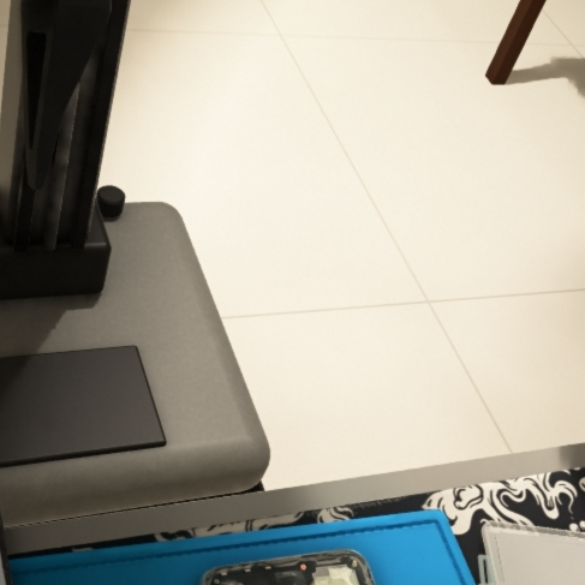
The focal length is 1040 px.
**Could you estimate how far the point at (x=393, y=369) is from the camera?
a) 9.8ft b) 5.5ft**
b

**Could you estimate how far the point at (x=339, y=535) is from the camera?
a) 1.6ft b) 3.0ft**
a

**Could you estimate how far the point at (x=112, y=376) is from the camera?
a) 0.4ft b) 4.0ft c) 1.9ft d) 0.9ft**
b

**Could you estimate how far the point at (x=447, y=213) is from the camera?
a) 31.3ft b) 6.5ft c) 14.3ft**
b

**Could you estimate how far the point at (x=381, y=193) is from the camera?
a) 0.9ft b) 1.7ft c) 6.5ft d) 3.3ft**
c

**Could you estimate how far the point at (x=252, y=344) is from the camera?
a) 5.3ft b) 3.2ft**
a

